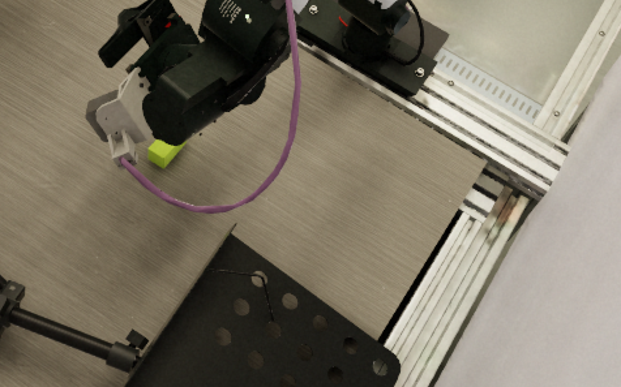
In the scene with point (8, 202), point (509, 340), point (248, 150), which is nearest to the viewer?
point (509, 340)

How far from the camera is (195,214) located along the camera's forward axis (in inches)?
40.85

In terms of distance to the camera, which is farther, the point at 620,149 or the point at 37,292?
the point at 37,292

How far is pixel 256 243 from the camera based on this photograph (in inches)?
40.65

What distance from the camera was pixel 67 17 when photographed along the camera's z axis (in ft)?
3.766

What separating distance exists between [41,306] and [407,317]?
1.400ft

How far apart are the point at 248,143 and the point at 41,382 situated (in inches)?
15.17

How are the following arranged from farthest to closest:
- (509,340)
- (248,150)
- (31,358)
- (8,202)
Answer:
(248,150)
(8,202)
(31,358)
(509,340)

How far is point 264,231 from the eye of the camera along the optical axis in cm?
104.2

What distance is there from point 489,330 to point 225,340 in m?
0.298

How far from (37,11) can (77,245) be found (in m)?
0.356

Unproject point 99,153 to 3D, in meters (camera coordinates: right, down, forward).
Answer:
(-0.262, -0.050, 1.056)

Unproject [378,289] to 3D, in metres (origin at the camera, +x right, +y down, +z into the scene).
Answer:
(0.083, 0.117, 1.030)

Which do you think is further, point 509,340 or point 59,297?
point 59,297

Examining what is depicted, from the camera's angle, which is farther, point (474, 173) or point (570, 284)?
point (474, 173)

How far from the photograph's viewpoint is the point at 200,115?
0.801 meters

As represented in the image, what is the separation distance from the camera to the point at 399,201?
1.095 metres

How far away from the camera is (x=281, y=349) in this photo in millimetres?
930

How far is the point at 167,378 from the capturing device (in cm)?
86.2

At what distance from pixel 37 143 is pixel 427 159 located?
1.643 ft

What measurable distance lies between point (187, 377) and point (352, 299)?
238mm

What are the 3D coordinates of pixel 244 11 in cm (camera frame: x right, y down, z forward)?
(-6.1, -16.9, 78.1)

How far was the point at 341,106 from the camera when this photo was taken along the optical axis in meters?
1.153
